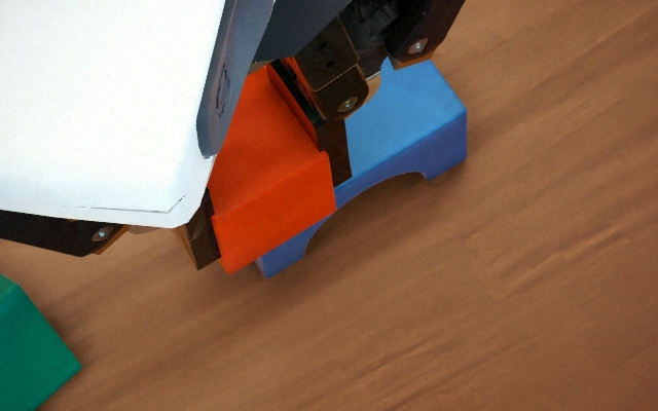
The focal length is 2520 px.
Estimate depth: point [471, 207]. I need it in inches. Round it. Digits only.
25
distance from point [647, 158] to point [296, 9], in inches? Round it. Digits only.
9
What is the depth value of point [296, 9], in inches? Round it. Digits only.
17
Is it point [109, 21] or point [647, 158] that's farther from the camera?
point [647, 158]
Roughly how far is point [363, 176] from point [654, 127] in the actual scene, in inches? Round it. Digits only.
3
Are the camera and point [363, 176] less than 10 inches apart? Return a boolean.
False
If I'm looking through this camera, how far away is point [654, 127], in inches? Round it. Digits only.
25
Depth of point [413, 155] from the viewer, in inches? Round it. Digits only.
24
